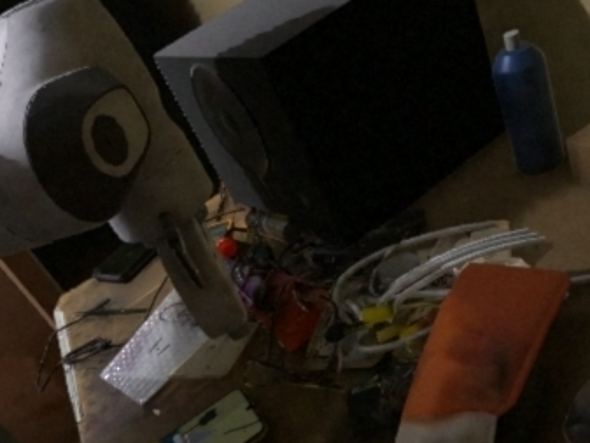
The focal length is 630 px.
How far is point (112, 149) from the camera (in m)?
0.387
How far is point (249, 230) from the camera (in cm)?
80.9
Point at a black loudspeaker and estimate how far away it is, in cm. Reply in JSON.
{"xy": [316, 60], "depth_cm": 62.8}
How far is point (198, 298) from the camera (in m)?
0.463
